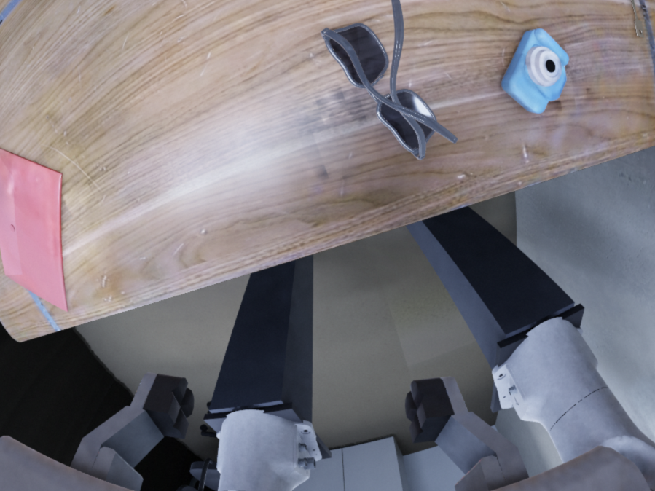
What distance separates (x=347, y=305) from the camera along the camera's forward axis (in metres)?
1.43

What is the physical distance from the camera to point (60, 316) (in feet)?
1.19

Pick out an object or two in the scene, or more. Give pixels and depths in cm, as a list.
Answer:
- glasses [406,123]: 26.7 cm
- flat red rectangle [38,204]: 27.3 cm

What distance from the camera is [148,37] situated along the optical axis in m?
0.22

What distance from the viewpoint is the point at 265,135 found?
0.886ft

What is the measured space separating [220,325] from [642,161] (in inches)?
69.65

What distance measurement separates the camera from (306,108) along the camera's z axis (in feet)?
0.86

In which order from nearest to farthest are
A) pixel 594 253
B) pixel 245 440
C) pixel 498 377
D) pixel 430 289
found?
pixel 245 440 → pixel 498 377 → pixel 594 253 → pixel 430 289

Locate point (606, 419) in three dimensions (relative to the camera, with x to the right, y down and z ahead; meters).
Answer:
(0.346, 0.210, 0.226)

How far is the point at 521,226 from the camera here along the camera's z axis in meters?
1.23

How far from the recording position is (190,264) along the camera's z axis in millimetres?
326

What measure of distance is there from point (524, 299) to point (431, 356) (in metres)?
1.33

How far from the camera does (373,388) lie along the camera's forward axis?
172.8 centimetres

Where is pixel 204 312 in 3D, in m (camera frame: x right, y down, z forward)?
(-0.609, 0.335, 1.430)

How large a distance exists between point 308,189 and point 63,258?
1.147 ft

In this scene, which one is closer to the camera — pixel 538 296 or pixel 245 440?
pixel 245 440

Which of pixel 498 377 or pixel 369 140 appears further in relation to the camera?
pixel 498 377

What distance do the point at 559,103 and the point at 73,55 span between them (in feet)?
1.76
